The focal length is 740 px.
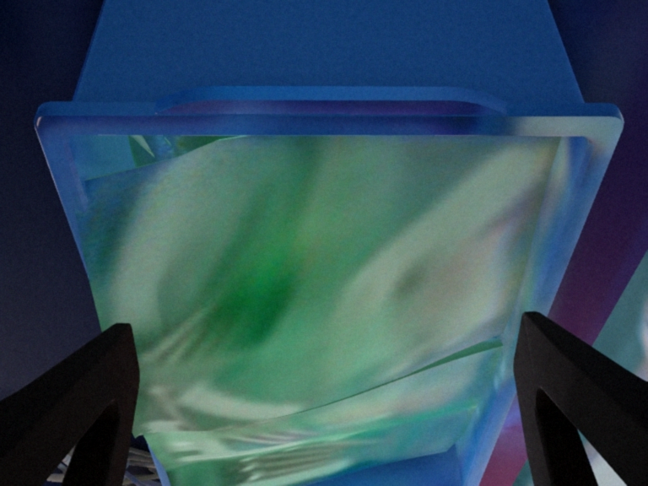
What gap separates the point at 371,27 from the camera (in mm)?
135

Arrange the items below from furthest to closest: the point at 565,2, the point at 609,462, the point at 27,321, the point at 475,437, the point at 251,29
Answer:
1. the point at 27,321
2. the point at 475,437
3. the point at 565,2
4. the point at 251,29
5. the point at 609,462

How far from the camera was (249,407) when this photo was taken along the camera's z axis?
6.46 inches

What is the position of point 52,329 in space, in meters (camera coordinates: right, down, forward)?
(-0.090, 0.029, 0.244)

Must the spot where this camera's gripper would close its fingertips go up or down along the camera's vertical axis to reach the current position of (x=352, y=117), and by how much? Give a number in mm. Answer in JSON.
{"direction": "up", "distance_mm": 39}

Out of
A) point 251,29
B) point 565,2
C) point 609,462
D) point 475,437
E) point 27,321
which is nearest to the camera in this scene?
point 609,462

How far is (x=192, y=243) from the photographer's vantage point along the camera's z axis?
141mm

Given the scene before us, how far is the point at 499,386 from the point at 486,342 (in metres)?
0.011

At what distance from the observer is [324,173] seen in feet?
0.455

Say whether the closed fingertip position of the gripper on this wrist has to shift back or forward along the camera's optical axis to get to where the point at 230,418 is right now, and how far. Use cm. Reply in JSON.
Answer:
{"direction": "forward", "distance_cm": 2.6}

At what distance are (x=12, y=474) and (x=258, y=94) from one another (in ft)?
0.207

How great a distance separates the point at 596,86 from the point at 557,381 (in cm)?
8.7

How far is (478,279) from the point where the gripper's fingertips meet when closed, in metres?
0.037

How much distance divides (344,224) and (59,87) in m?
0.079

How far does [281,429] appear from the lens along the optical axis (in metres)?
0.177

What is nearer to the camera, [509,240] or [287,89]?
[287,89]

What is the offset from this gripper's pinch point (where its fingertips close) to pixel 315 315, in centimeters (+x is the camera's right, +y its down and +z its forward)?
(-0.2, -0.4, 1.0)

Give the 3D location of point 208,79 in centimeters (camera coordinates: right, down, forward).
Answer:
(-1.9, -2.8, 12.5)

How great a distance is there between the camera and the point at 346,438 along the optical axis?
0.670 ft

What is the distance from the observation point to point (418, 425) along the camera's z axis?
20.7cm

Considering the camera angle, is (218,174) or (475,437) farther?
(475,437)

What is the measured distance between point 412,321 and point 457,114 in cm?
5.7

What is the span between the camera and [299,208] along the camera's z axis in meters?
0.142

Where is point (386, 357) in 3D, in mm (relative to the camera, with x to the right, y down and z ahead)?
(14, 25, 164)

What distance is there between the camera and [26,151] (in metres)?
0.187

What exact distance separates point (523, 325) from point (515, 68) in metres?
0.046

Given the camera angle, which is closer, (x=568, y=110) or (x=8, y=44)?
(x=568, y=110)
